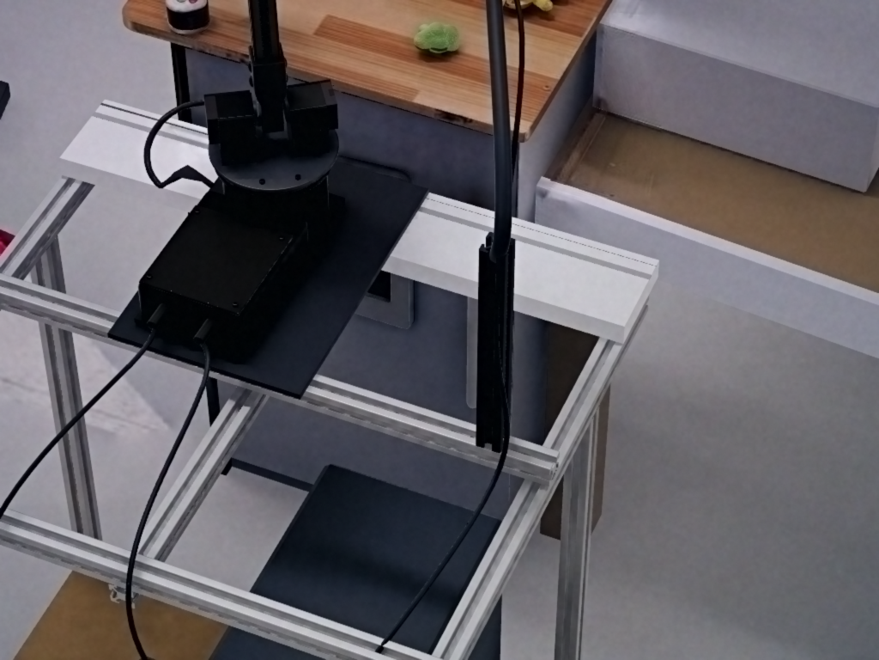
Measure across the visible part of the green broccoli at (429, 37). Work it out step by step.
Actual size ≈ 3.9 cm
Opposite edges: (414, 36), (458, 40)
Size in the image = √((458 - 414)² + (40 - 36)²) = 44 px
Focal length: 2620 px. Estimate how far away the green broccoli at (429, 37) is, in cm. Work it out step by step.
Distance from the camera = focal length · actual size / size in the image = 2620 · 3.9 / 44 = 232.2 cm
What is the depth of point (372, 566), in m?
2.08
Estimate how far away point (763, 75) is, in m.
2.30
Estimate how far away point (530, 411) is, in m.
2.57
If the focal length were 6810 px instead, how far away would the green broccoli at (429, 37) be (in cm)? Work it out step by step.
Distance from the camera = focal length · actual size / size in the image = 6810 · 3.9 / 44 = 603.6 cm
